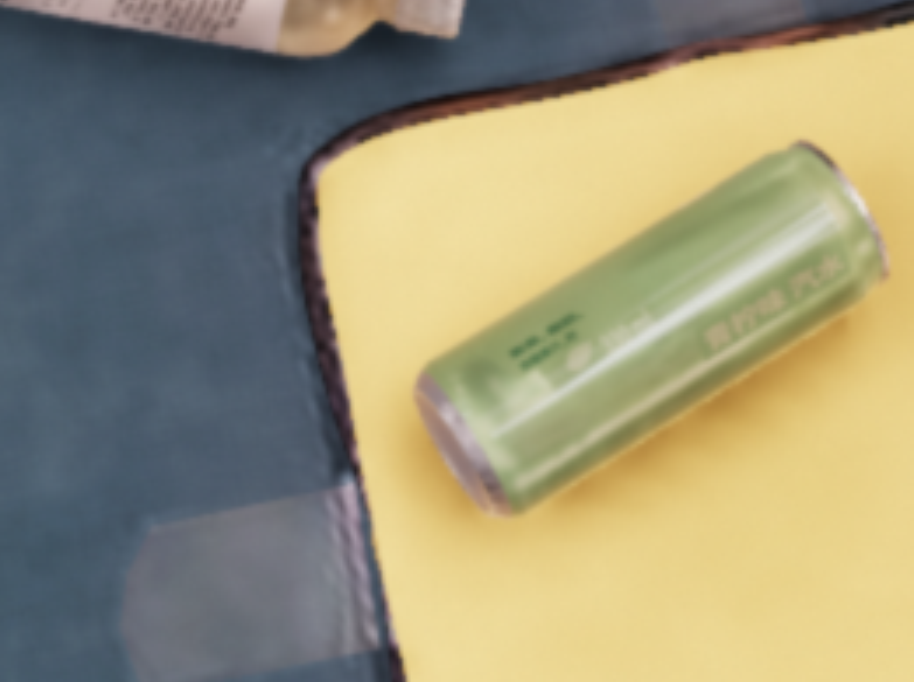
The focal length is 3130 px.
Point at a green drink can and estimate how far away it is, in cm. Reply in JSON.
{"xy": [688, 337], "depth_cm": 95.7}
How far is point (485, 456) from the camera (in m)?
0.942
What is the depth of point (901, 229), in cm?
103.0
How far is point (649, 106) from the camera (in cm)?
103.7
